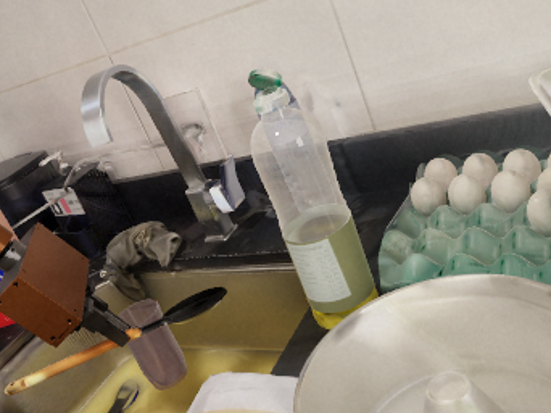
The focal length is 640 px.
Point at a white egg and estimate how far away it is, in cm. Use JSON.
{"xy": [426, 191], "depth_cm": 73.6}
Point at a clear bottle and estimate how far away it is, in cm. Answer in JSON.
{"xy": [303, 171], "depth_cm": 57.4}
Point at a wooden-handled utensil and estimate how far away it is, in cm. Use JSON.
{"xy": [198, 300], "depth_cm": 80.2}
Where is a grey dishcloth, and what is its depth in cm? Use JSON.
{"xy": [137, 241], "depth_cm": 101.0}
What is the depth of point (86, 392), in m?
1.007
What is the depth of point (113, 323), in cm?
78.0
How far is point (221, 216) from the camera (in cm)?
95.5
